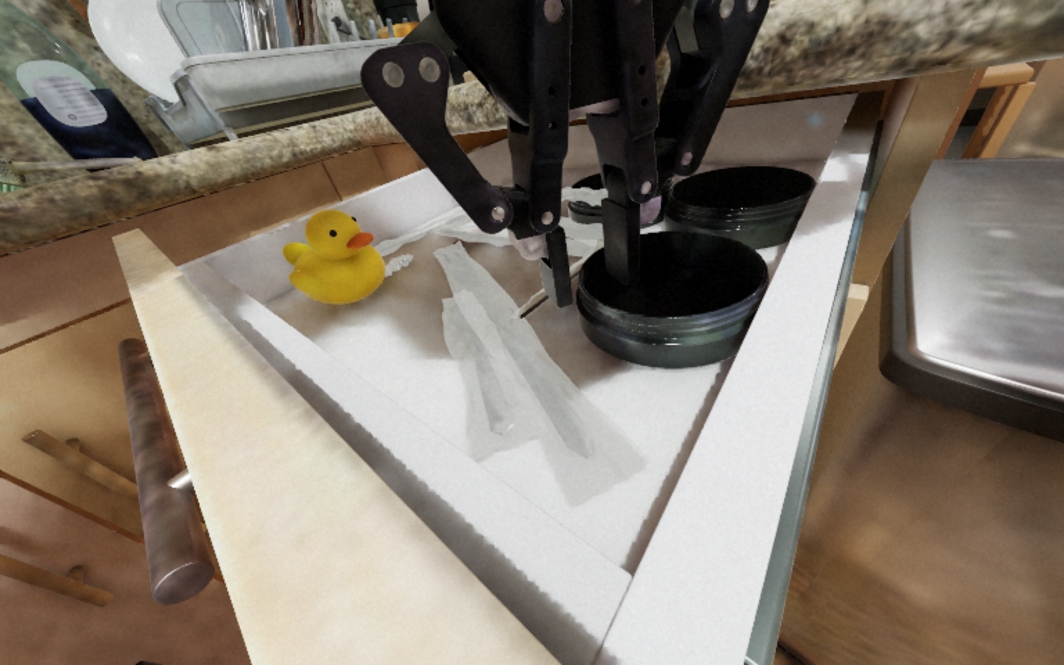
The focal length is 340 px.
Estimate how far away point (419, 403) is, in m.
0.174
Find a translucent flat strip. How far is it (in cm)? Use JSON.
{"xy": [510, 410], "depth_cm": 14.9}
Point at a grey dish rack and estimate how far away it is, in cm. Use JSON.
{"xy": [209, 110], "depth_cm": 48.8}
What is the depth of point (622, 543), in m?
0.107
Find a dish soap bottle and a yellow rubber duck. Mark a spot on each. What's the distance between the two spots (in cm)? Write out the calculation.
Dish soap bottle: pixel (76, 92), depth ≈ 56.1 cm
Yellow rubber duck: pixel (334, 268), depth ≈ 25.5 cm
Offset across the image ≈ 69.9 cm
Depth offset = 56.1 − 25.5 = 30.6 cm
Straight-line distance = √(offset across the image² + depth offset²) = √(69.9² + 30.6²) = 76.3 cm
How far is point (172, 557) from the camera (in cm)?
8.3
